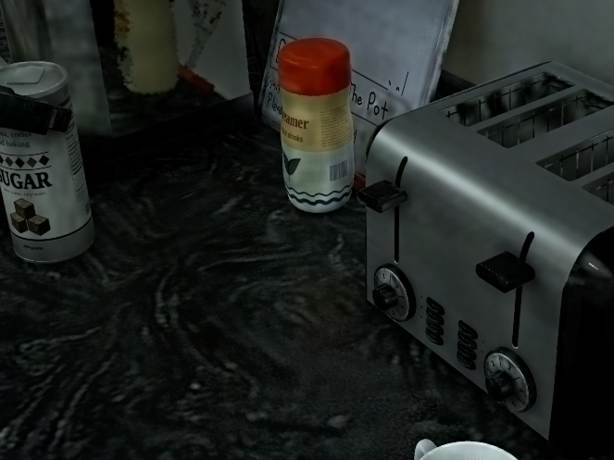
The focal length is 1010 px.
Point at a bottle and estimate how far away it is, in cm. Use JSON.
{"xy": [331, 170], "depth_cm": 102.6}
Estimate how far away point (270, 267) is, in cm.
97.0
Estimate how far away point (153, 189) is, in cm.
109.5
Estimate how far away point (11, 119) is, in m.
0.83
